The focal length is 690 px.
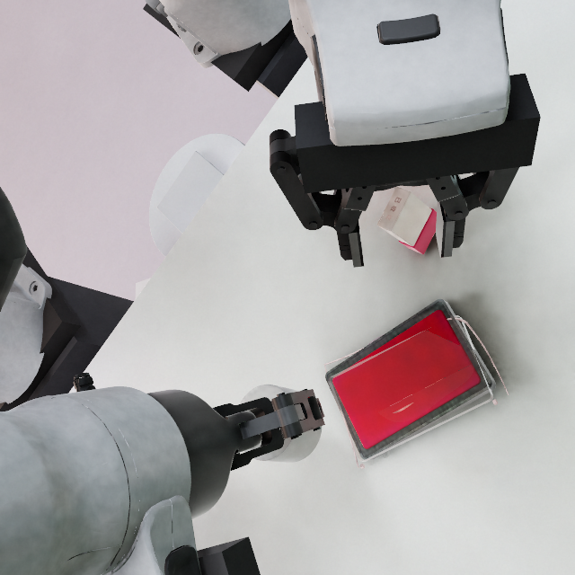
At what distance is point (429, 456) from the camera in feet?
1.787

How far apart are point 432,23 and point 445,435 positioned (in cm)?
37.2

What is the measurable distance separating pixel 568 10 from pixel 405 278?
255 mm

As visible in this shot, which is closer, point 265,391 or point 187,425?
point 187,425

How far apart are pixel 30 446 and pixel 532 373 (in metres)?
0.374

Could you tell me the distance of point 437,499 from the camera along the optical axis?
21.01 inches

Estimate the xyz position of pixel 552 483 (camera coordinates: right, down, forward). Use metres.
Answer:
(0.188, 0.139, 0.492)

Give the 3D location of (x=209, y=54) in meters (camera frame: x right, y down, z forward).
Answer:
(-0.084, -0.251, 0.747)

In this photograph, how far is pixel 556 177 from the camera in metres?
0.540

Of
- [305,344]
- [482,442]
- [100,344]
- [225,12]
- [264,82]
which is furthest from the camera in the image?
[100,344]

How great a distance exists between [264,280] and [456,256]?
0.632 ft

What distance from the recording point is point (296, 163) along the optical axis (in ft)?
1.211

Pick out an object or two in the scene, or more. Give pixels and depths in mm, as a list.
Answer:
- stamp (408, 209): 540 mm

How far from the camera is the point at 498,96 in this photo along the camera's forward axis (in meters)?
0.235

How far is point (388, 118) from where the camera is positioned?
0.239 m

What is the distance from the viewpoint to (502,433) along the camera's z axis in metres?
0.518

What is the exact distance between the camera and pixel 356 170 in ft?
0.893

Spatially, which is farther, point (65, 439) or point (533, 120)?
point (65, 439)
